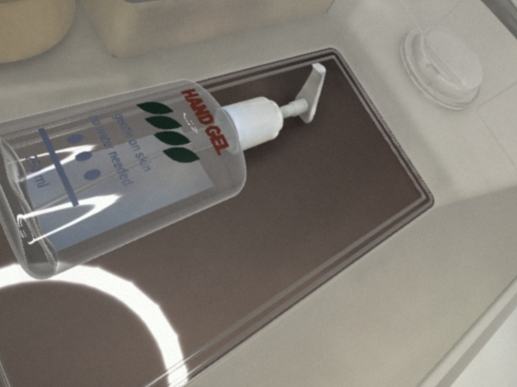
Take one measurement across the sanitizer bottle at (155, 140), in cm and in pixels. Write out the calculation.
Real size: about 7.1 cm
Edges: (143, 87), (175, 221)
Apparent size = sqrt((175 - 143)^2 + (221 - 87)^2) = 138 px
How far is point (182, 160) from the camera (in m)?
0.177
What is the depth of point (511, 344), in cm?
26.4
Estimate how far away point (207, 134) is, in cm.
18.8
